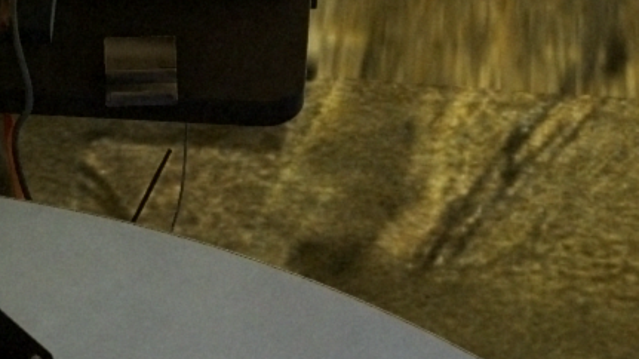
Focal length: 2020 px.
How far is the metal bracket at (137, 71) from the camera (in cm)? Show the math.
Real size ≈ 4.3 cm
Endpoints: (105, 72), (176, 70)
Size in pixels = √((176 − 105)² + (72 − 70)²) = 71 px
Distance from the camera = focal length × real size / size in pixels = 2020 × 4.3 / 71 = 122.3 cm
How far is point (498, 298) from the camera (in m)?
2.15
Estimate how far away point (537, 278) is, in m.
2.17
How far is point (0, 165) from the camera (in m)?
1.28
